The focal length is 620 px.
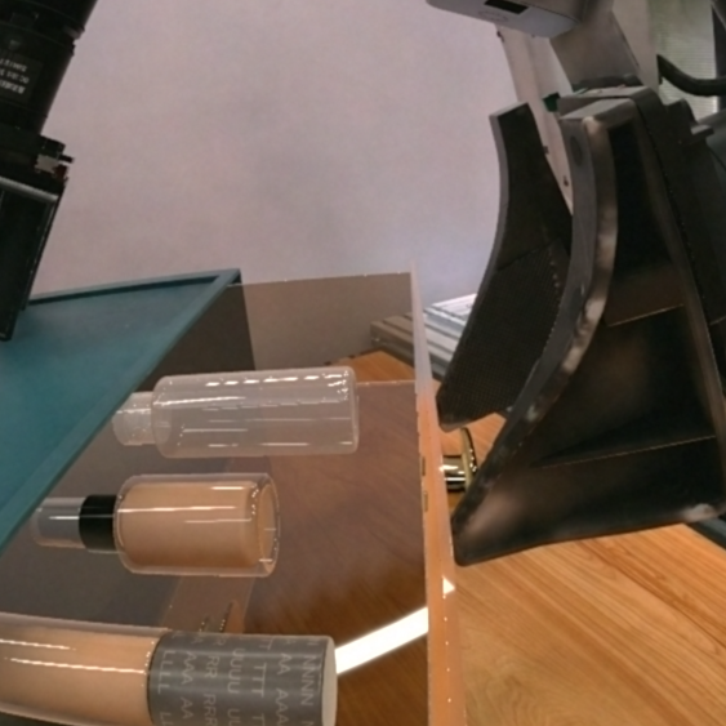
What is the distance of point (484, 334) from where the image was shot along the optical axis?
224 mm

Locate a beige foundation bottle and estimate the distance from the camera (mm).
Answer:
(209, 529), 192 mm

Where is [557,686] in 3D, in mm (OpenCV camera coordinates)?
(94, 147, 251)

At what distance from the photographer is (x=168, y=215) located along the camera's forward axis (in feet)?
1.93

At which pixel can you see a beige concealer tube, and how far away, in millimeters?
[97,686], 132 millimeters

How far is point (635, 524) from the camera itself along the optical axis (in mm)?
144

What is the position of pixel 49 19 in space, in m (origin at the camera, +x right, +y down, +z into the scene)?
(-0.144, -0.170, 0.240)

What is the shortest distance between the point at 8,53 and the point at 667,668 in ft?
1.42

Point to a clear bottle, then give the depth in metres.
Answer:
[276,419], 0.267 metres

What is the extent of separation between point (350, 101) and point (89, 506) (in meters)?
0.57

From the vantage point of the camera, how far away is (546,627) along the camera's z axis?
28.8 cm

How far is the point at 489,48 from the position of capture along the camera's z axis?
717 millimetres

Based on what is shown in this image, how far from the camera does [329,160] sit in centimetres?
65.8

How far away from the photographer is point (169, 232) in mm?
593

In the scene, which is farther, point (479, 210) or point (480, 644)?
point (479, 210)

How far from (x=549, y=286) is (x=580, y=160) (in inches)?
4.12

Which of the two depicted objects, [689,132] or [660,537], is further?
[660,537]

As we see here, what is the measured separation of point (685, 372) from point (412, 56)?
644mm

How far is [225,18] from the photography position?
55.2 cm
